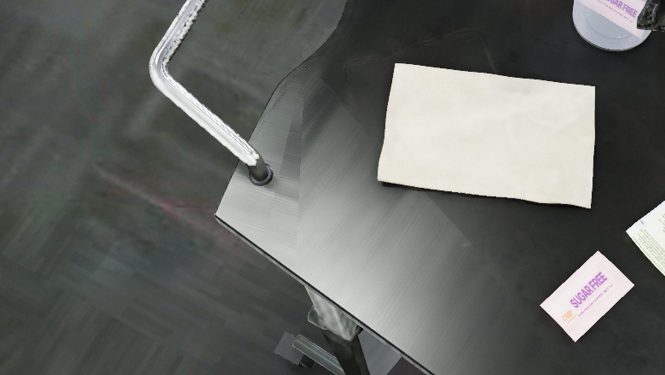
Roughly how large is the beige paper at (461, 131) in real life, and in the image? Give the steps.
Actual span: about 16.5 cm
Opposite edges: (385, 122), (594, 148)
Span in the image = sqrt((594 - 385)^2 + (148 - 122)^2) = 211 px
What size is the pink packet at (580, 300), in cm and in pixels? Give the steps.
Actual span: about 6.1 cm
Opposite edges: (558, 322), (616, 267)
Span in the image = sqrt((616 - 558)^2 + (322 - 267)^2) = 80 px
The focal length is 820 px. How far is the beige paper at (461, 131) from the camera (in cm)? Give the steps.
Distance from the camera = focal length * actual span / span in the image = 820 * 16.5 / 211 = 64.1 cm
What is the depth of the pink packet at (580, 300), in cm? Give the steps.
Distance from the camera = focal length * actual span / span in the image = 820 * 6.1 / 80 = 62.5 cm
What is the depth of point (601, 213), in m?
0.620
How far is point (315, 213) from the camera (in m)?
0.633
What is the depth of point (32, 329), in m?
1.613
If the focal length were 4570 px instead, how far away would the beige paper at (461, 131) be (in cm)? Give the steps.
Distance from the camera = focal length * actual span / span in the image = 4570 * 16.5 / 211 = 357.4 cm
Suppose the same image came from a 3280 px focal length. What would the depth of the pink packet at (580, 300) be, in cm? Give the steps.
Distance from the camera = focal length * actual span / span in the image = 3280 * 6.1 / 80 = 250.1 cm
